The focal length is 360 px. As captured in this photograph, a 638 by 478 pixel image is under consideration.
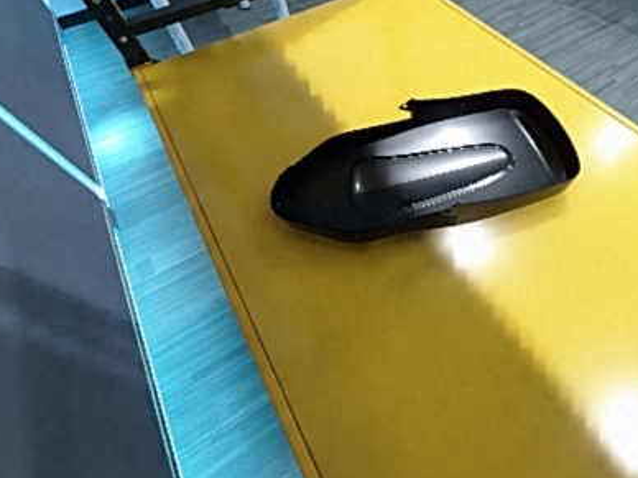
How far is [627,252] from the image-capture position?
303 millimetres

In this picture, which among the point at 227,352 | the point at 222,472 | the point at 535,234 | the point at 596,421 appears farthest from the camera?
the point at 227,352

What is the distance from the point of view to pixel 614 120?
1.216ft

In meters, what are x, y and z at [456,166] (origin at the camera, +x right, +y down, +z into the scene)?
(0.157, -0.082, 0.384)

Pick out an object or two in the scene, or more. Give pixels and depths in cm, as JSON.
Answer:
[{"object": "black plastic housing", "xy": [508, 128], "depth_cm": 38.7}]

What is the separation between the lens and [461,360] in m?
0.301

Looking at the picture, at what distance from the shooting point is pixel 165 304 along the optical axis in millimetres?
1275

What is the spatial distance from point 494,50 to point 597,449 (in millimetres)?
487

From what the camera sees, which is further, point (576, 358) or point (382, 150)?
point (382, 150)

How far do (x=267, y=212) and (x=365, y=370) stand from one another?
192mm

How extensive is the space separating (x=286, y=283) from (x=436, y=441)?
0.183m

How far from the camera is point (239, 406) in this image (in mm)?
1087

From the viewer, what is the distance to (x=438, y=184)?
379mm

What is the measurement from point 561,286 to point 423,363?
0.479 ft

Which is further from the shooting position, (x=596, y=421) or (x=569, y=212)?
(x=569, y=212)

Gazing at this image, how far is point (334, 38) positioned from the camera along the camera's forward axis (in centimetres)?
54.2

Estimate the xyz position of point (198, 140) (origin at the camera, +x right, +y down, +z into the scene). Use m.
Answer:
(-0.144, -0.127, 0.485)

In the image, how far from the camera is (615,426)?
254 mm
